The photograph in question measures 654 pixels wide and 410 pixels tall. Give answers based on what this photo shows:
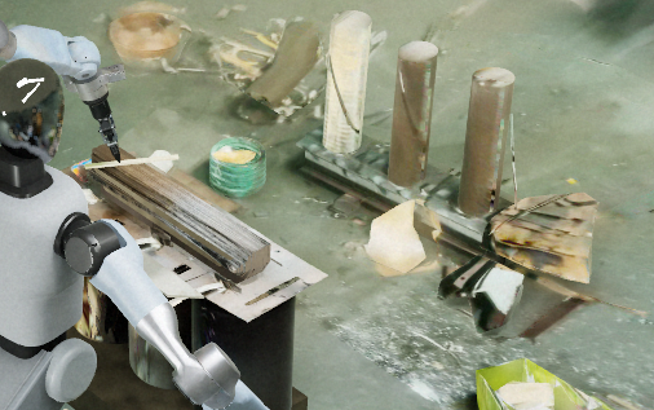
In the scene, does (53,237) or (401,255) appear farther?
(401,255)

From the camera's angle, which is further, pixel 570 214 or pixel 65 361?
pixel 570 214

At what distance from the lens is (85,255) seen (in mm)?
3579

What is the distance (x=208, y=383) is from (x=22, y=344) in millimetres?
520

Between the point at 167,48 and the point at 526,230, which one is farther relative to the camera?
the point at 167,48

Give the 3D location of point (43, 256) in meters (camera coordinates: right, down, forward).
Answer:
(-0.588, 0.107, 3.646)

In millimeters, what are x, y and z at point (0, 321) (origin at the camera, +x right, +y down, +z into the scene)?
(-707, 252, 3808)

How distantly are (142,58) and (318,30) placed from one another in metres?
0.63

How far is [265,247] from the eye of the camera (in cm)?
422.1

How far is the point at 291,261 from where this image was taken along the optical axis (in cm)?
435.9

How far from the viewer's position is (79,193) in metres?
3.68

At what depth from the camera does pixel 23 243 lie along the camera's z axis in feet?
11.87

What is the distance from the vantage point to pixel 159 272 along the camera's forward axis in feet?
13.94

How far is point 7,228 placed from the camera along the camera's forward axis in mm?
3611

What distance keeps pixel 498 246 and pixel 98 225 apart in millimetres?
1814

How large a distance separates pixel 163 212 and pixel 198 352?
888 millimetres

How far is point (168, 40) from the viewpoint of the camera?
20.942ft

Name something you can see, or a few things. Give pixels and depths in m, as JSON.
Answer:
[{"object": "brownish-grey curved block", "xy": [297, 36], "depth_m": 6.019}, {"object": "orange-tan bowl", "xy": [132, 38], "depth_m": 6.378}]
